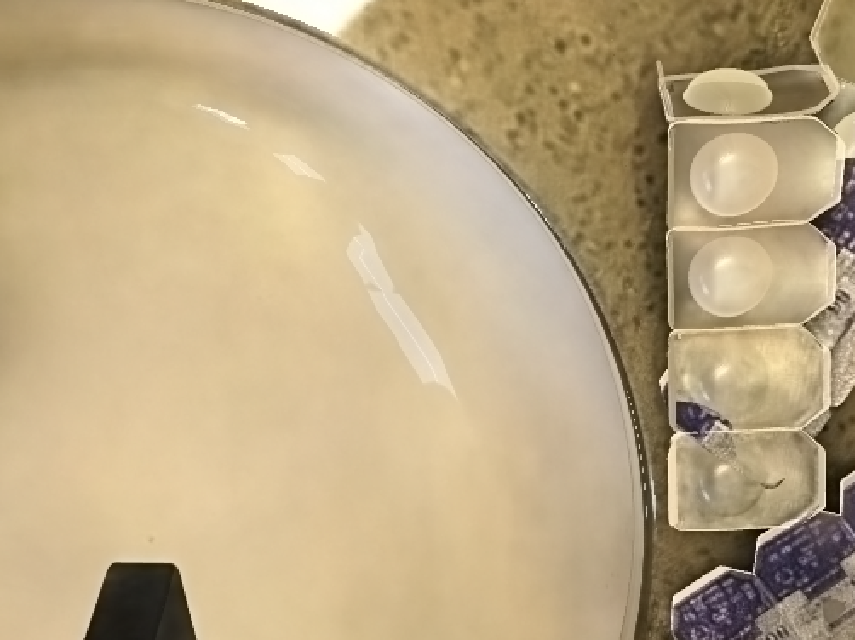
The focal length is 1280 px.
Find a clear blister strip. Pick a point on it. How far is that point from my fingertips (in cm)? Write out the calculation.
Where the fingertips would meet: at (565, 543), depth ≈ 16.1 cm
Clear blister strip: at (743, 341), depth ≈ 35.4 cm
Forward = object depth - fingertip depth = 35.4 - 16.1 = 19.3 cm
Right of the fingertips ≈ 5.2 cm
Down from the fingertips ≈ -4.6 cm
Straight-line distance = √(forward² + right² + down²) = √(19.3² + 5.2² + (-4.6)²) = 20.5 cm
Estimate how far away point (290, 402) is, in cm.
48.9
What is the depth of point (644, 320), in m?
0.36
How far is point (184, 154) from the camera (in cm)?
46.4
